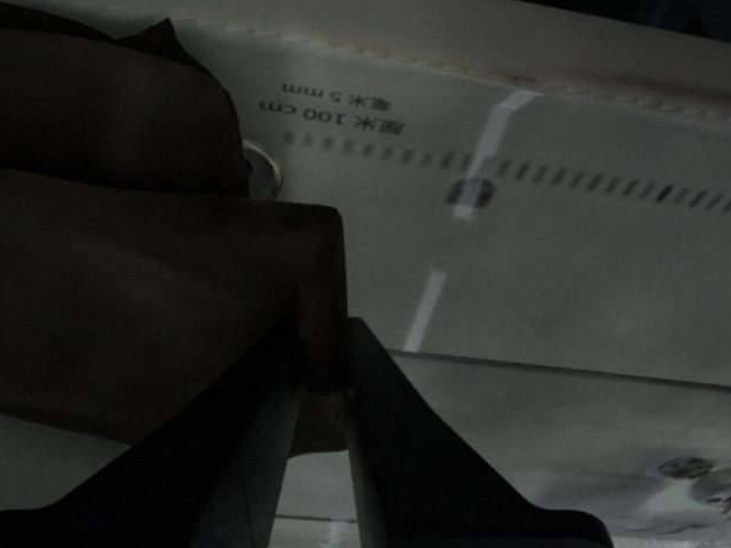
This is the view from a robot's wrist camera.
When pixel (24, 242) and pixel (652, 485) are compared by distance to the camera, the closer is pixel (24, 242).
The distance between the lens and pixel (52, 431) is 25.3 cm.
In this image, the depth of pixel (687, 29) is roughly 102.3 cm.
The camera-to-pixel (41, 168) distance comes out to 15.0 cm.
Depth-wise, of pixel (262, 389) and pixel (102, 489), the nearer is pixel (102, 489).
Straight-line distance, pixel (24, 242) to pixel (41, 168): 1.5 cm.
